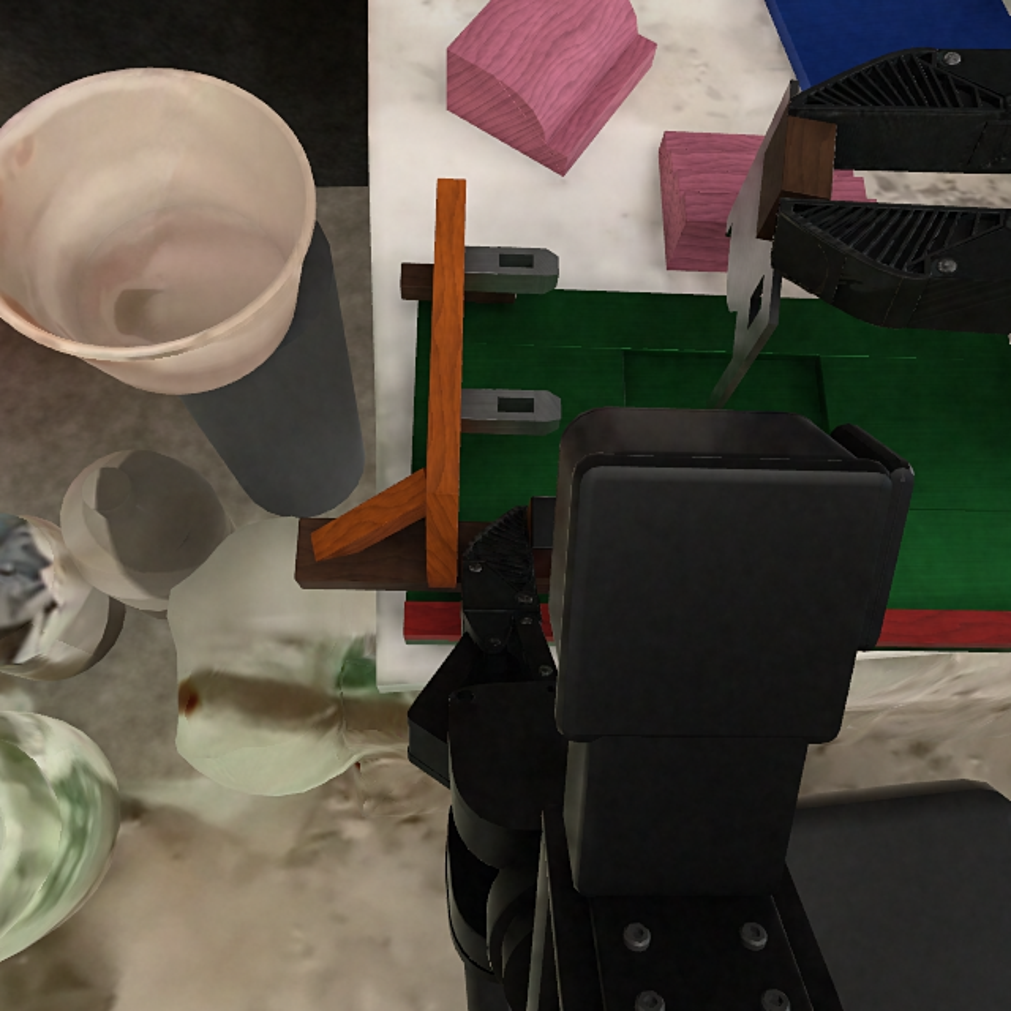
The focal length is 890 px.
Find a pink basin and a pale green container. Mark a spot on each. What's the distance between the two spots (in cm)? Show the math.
Pink basin: pixel (168, 188), depth ≈ 81.3 cm
Pale green container: pixel (240, 661), depth ≈ 88.8 cm
Offset across the image ≈ 44.9 cm
Depth offset = 88.8 − 81.3 = 7.5 cm
Distance = √(offset across the image² + depth offset²) = √(44.9² + 7.5²) = 45.5 cm
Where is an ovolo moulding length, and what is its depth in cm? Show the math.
Location: (547, 84)
Edges: (481, 10), (612, 114)
Apparent size = √((612 − 481)² + (114 − 10)²) = 167 px
True size ≈ 8.1 cm
Depth = focal length × true size / apparent size = 890 × 8.1 / 167 = 43.2 cm
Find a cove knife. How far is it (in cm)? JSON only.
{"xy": [804, 161], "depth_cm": 26.3}
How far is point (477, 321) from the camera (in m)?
0.41
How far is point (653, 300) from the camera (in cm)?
41.5
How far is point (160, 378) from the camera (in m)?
0.72
